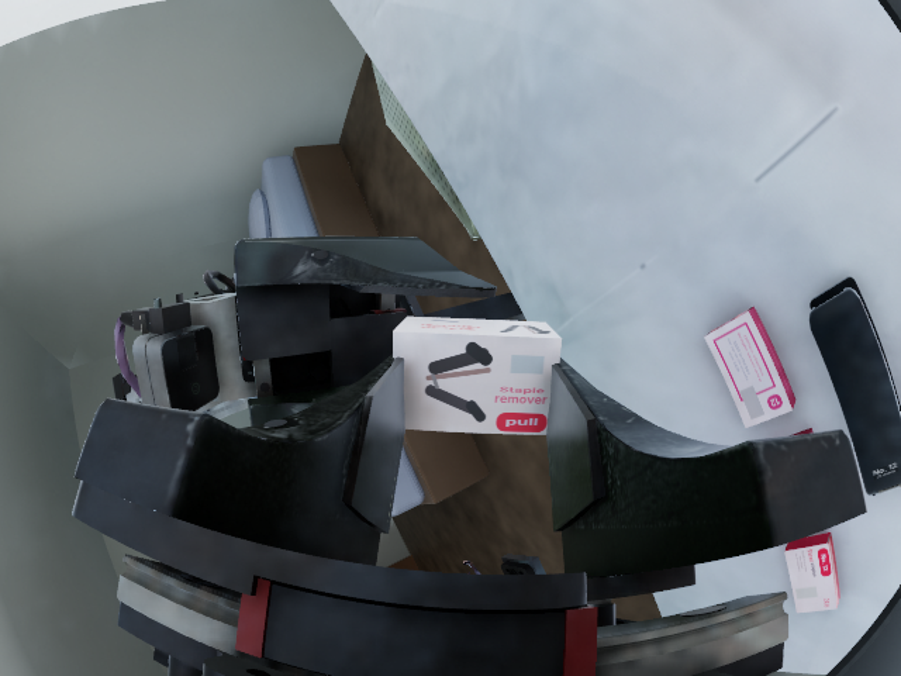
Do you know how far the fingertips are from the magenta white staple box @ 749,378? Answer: 0.177 m
